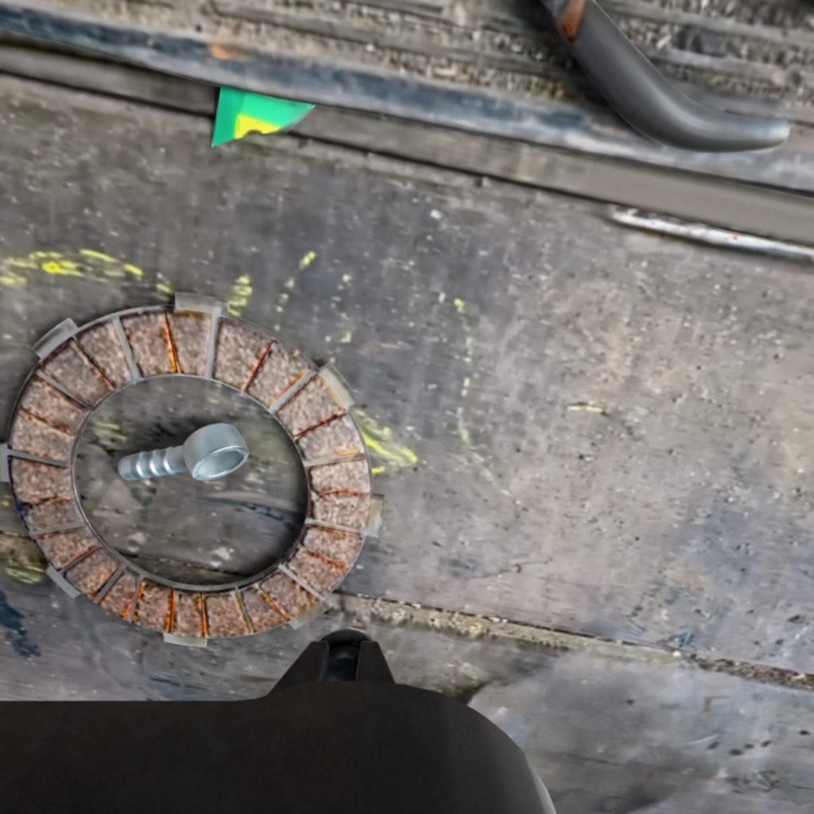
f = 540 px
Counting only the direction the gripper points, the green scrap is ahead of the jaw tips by 4.1 cm.
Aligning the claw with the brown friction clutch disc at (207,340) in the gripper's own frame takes 3.8 cm to the left and 7.0 cm up.
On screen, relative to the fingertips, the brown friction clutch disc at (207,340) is higher.
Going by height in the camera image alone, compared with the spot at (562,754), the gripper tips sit higher.
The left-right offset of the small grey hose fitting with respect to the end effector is 3.7 cm to the left.
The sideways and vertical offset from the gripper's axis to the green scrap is 2.5 cm to the left and 12.4 cm up.
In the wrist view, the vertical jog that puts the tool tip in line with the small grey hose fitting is 4.4 cm up.
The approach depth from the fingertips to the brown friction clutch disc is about 4.0 cm.
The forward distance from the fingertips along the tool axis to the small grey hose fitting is 2.7 cm.
